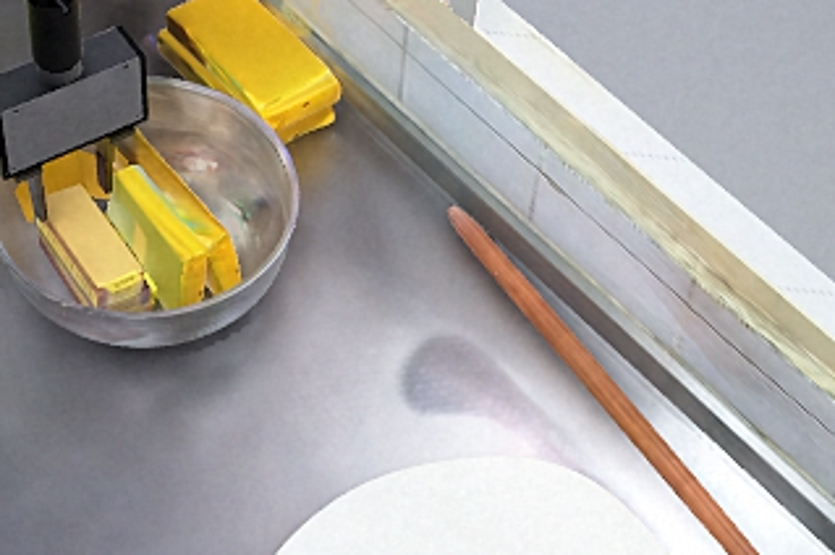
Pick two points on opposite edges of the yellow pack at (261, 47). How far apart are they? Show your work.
Physical size: about 9.1 cm
Edges: (224, 86), (282, 25)
Size in pixels = sqrt((282 - 224)^2 + (86 - 25)^2) = 84 px
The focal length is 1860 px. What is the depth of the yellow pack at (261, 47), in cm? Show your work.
Distance = focal length * physical size / size in pixels = 1860 * 9.1 / 84 = 201.5 cm
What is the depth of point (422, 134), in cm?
189.7
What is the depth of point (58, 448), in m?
1.675
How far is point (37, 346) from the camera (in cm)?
174.3
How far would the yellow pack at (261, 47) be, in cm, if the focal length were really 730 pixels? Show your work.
Distance = focal length * physical size / size in pixels = 730 * 9.1 / 84 = 79.1 cm
